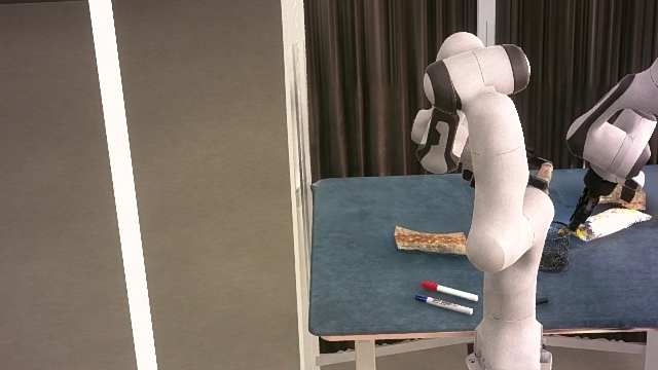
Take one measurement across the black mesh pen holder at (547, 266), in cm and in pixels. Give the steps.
Actual span ~ 12.4 cm
Edges: (551, 273), (564, 223)
Span in the image = sqrt((564 - 551)**2 + (273 - 223)**2) = 52 px
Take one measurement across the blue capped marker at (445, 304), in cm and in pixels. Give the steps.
Actual span ~ 11.5 cm
Edges: (426, 299), (472, 312)
Span in the image = sqrt((472 - 426)**2 + (312 - 299)**2) = 48 px
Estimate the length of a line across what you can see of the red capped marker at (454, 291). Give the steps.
Actual span ~ 10.3 cm
Edges: (437, 287), (478, 298)
Span in the image = sqrt((478 - 437)**2 + (298 - 287)**2) = 42 px
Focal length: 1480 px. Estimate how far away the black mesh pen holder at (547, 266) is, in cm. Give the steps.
Distance from the camera = focal length * actual span / span in the image = 1480 * 12.4 / 52 = 352.9 cm
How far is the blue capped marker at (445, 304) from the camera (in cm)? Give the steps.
Distance from the camera = focal length * actual span / span in the image = 1480 * 11.5 / 48 = 354.6 cm
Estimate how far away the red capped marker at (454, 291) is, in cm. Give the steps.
Distance from the camera = focal length * actual span / span in the image = 1480 * 10.3 / 42 = 363.0 cm
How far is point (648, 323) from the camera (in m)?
3.369
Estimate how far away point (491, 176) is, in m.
2.978
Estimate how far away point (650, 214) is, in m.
3.780
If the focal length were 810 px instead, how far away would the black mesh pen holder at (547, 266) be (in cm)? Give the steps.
Distance from the camera = focal length * actual span / span in the image = 810 * 12.4 / 52 = 193.2 cm
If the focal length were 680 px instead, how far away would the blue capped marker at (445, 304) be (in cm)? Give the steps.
Distance from the camera = focal length * actual span / span in the image = 680 * 11.5 / 48 = 162.9 cm
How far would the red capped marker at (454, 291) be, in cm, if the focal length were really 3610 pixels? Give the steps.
Distance from the camera = focal length * actual span / span in the image = 3610 * 10.3 / 42 = 885.3 cm
